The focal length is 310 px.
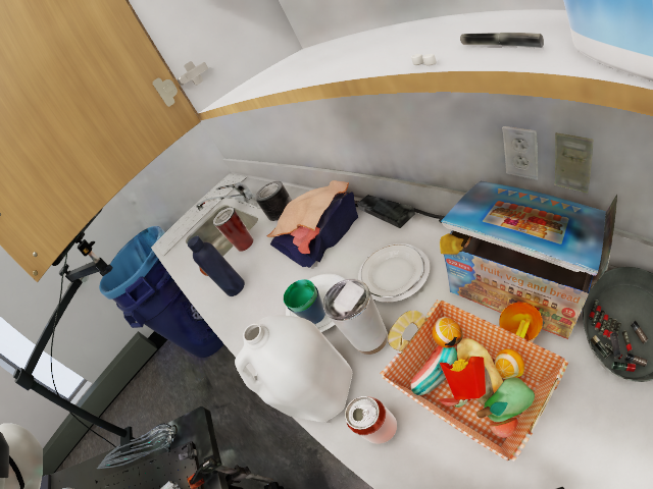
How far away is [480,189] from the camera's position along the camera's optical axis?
0.565m

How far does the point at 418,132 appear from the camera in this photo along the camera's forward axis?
0.665 m

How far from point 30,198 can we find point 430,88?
1.980 ft

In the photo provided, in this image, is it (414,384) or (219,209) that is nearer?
(414,384)

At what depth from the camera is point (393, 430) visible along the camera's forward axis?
46.5cm

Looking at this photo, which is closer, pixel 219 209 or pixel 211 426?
pixel 211 426

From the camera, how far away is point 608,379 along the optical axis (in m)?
0.358

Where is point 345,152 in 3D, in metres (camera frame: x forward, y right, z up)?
(0.908, 0.056, 0.276)

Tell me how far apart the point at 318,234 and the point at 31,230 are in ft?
2.332

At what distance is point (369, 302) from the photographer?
1.733ft

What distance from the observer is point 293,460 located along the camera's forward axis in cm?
127.4

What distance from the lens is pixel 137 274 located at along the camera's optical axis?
56.79 inches

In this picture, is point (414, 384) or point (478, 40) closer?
point (478, 40)

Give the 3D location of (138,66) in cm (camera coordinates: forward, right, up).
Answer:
(43.7, -34.5, 32.7)

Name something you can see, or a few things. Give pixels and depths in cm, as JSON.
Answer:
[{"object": "white plate", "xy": [406, 263], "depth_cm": 74.9}, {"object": "red-pink toy fruit", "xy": [502, 428], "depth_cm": 36.8}, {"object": "red toy", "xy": [474, 376], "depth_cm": 41.6}, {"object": "blue cardboard food box", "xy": [492, 266], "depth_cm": 48.1}, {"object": "white plastic gallon jug", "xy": [284, 341], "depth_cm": 46.4}, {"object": "black marker", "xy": [508, 41], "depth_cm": 18.9}]

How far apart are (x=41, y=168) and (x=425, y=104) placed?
747mm

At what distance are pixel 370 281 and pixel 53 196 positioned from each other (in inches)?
27.51

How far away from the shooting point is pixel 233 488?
1.904 feet
